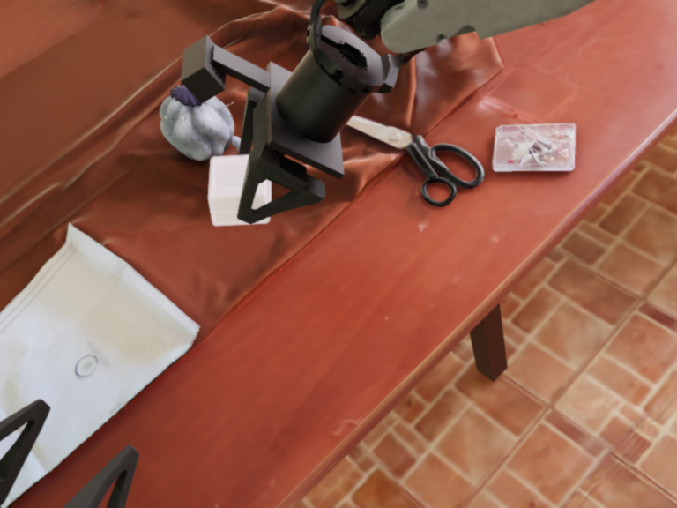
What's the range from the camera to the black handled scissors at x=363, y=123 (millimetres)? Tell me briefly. 843 mm from the camera.
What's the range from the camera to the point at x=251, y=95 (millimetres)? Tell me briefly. 634 mm from the camera.
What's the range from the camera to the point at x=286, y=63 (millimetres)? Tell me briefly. 950 mm from the camera.
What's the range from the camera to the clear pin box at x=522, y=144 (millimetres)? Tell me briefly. 772 mm from the camera.
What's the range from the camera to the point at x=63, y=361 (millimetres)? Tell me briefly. 758 mm from the camera.
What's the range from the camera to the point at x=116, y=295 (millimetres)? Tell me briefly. 782 mm from the camera.
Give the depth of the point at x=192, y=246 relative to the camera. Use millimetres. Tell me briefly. 810 mm from the camera.
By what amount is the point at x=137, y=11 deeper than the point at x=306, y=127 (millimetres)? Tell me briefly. About 518 mm.
